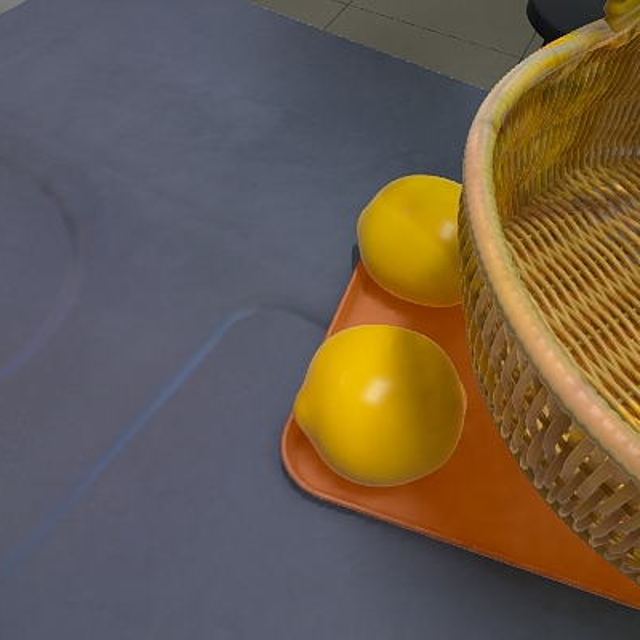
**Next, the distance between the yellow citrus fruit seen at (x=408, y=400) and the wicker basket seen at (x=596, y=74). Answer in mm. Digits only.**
151

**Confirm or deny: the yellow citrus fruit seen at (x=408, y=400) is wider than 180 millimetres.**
no

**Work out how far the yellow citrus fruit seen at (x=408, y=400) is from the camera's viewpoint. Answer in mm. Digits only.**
273

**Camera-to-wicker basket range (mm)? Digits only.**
246

